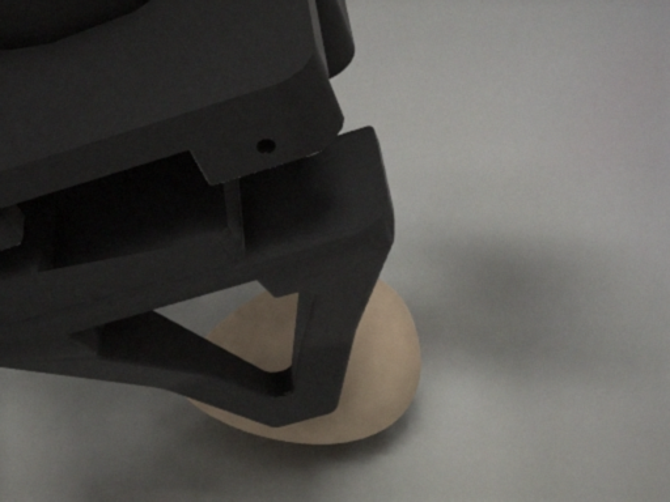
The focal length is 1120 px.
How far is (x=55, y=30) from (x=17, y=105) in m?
0.013

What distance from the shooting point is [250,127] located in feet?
0.453

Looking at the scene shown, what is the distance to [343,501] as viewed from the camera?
0.254 metres

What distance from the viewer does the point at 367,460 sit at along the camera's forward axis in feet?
0.858

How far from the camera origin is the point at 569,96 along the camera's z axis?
0.350 metres

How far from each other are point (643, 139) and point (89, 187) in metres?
0.215

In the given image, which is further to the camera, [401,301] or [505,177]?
[505,177]

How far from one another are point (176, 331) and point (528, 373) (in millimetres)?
112

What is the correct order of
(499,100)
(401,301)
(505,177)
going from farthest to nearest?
(499,100), (505,177), (401,301)

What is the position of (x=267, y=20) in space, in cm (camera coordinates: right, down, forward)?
(-0.9, -2.9, 14.2)

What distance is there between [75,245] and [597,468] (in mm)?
150

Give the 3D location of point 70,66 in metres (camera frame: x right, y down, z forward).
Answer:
(-0.035, -0.025, 0.148)

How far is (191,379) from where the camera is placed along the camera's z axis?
0.200 m

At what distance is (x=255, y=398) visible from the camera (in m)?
0.211

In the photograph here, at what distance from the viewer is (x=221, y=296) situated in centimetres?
29.5

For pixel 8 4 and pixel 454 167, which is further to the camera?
pixel 454 167

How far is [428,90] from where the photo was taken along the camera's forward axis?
13.82 inches

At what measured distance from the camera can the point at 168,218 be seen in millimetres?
157

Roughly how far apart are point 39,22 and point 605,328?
0.183 metres

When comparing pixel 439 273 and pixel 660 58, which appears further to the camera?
pixel 660 58

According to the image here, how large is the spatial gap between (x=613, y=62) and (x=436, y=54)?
0.057m

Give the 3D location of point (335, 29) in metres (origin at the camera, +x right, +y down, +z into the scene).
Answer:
(0.000, -0.033, 0.169)

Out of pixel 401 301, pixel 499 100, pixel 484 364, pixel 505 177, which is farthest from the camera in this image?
pixel 499 100
